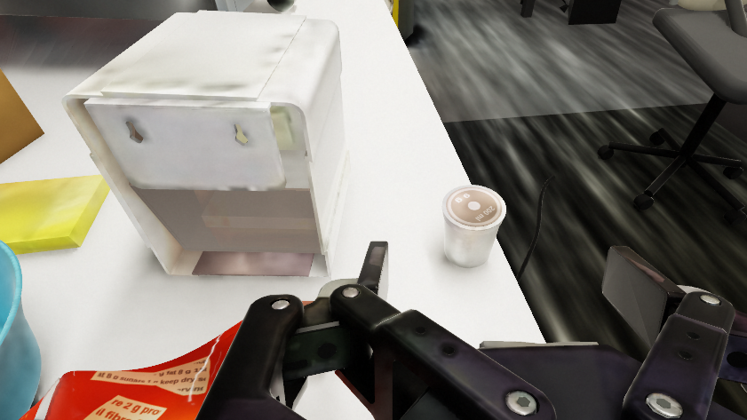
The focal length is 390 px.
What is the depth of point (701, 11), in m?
1.48
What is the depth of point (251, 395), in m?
0.08
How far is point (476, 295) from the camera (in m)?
0.28
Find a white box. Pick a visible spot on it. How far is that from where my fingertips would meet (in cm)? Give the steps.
Where the fingertips would meet: at (490, 250), depth ~ 17.1 cm
White box: at (172, 134), depth ~ 19.2 cm
Ahead = object depth - fingertip depth = 19.2 - 17.1 = 2.1 cm
Right of the fingertips ~ -15.2 cm
Down from the fingertips ~ -5.4 cm
Distance = sqrt(ahead**2 + right**2 + down**2) = sqrt(2.1**2 + (-15.2)**2 + (-5.4)**2) = 16.3 cm
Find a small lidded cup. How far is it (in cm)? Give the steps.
Location: (465, 210)
Opposite edges: (452, 262), (482, 186)
Size in pixels = sqrt((482 - 452)**2 + (262 - 186)**2) = 82 px
True size ~ 6.1 cm
Depth = focal length * true size / size in pixels = 390 * 6.1 / 82 = 29.0 cm
